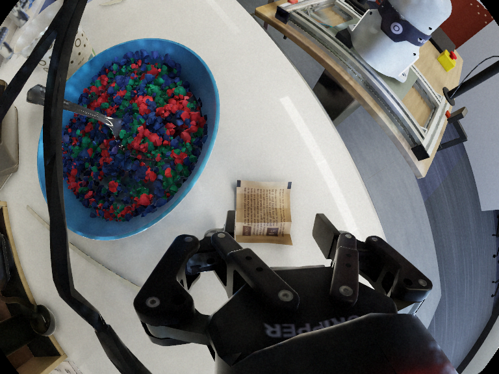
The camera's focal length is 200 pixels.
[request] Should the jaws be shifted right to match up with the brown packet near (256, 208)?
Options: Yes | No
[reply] No
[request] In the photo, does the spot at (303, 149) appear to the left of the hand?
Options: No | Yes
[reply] No
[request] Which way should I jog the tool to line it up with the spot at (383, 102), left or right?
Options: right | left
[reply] right
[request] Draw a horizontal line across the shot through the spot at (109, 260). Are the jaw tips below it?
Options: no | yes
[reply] no
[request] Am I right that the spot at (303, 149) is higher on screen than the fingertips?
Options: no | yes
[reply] yes
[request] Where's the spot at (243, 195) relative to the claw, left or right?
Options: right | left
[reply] left
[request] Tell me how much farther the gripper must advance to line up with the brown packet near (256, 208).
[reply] 1.7 cm
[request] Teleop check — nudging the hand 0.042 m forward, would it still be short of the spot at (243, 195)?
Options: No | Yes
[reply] No
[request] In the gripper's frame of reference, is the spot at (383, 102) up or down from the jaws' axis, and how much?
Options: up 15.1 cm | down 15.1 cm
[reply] up 15.1 cm
